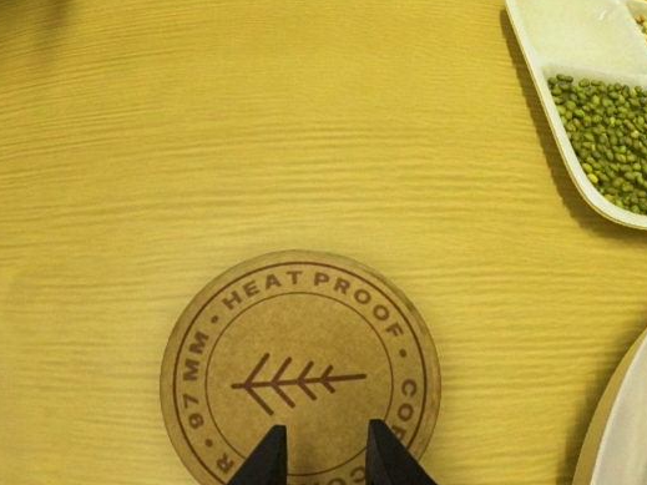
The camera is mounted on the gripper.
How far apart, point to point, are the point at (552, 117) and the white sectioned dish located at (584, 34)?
0.098 metres.
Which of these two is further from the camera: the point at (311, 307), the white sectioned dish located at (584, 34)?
The white sectioned dish located at (584, 34).
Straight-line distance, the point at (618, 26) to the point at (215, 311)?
0.270 metres.
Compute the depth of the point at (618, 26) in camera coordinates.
0.232 metres.
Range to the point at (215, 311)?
0.167 metres.
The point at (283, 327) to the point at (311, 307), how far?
0.012 metres.
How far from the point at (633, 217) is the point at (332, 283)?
0.125 metres.
